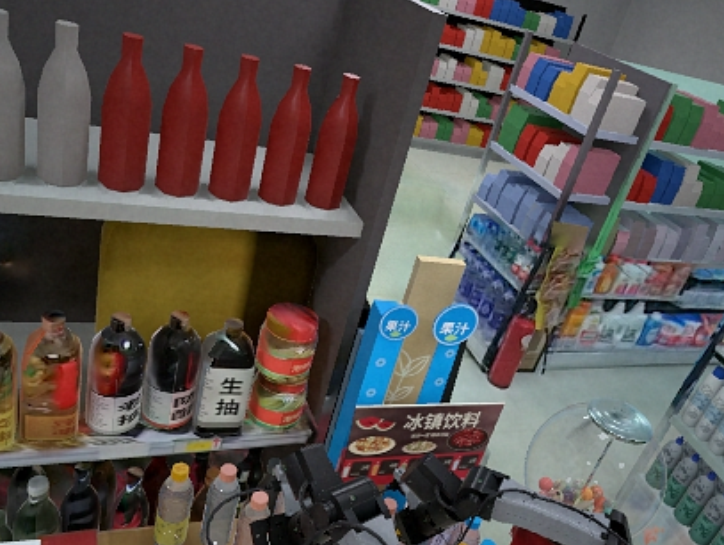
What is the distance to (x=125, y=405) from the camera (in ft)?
4.01

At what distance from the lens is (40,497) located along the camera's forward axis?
1248 millimetres

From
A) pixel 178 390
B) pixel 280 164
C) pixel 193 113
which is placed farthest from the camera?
pixel 178 390

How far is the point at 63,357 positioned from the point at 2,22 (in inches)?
20.29

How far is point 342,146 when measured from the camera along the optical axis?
1.18 m

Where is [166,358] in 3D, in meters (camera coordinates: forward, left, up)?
(1.217, 0.352, -0.156)

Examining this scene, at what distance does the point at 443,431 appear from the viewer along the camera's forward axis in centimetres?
136.5

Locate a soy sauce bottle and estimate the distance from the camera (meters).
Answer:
(116,353), 1.168 meters

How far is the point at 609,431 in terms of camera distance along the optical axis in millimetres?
1285

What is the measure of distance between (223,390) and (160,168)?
42.5 centimetres

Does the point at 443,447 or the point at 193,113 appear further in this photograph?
the point at 443,447

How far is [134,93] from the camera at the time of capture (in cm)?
102.5

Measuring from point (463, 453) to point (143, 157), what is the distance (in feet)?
2.85

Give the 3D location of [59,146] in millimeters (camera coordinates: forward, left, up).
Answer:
(1023, 452, 187)

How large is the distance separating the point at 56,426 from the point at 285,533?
0.48m

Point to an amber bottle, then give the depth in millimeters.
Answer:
(52, 406), 1161 millimeters

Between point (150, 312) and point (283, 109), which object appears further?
point (150, 312)

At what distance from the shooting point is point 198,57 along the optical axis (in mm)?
1046

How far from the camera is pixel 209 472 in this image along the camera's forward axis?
138.5cm
